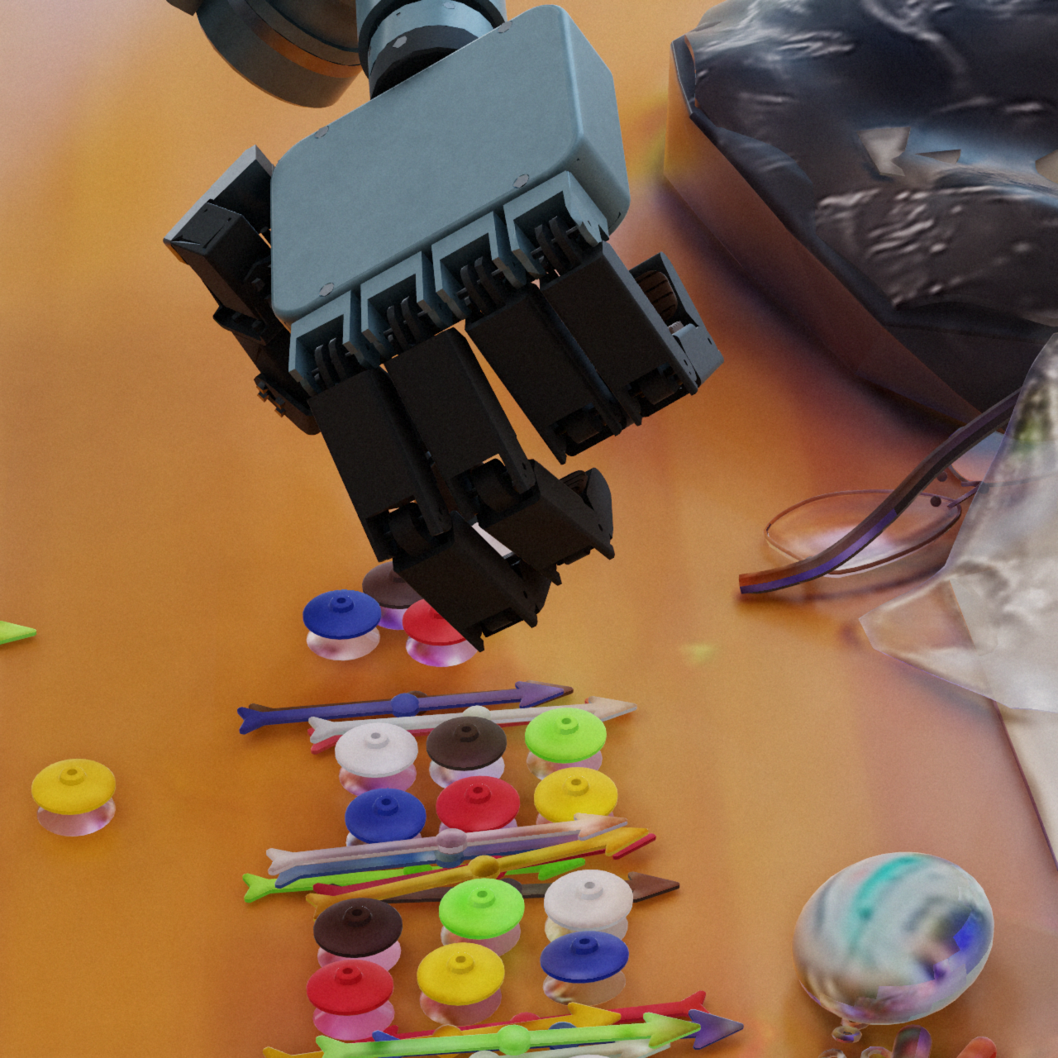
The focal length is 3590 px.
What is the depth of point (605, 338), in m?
1.019
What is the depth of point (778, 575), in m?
1.139
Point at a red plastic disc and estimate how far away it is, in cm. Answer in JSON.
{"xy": [353, 1011], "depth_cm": 96.4}
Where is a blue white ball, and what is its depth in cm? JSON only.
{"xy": [922, 918], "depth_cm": 96.6}
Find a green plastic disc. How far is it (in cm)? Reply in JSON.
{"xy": [488, 916], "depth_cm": 99.7}
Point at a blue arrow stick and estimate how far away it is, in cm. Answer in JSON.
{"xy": [528, 694], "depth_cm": 109.3}
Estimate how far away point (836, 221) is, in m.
1.224
